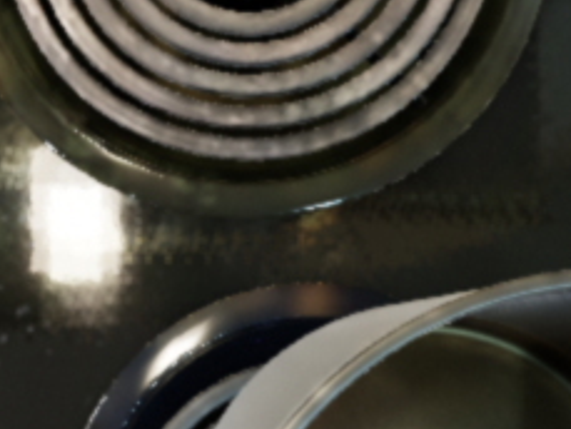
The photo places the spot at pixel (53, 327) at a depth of twenty-five centimetres.
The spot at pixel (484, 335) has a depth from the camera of twenty-six centimetres.
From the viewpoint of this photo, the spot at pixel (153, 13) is twenty-seven centimetres away.
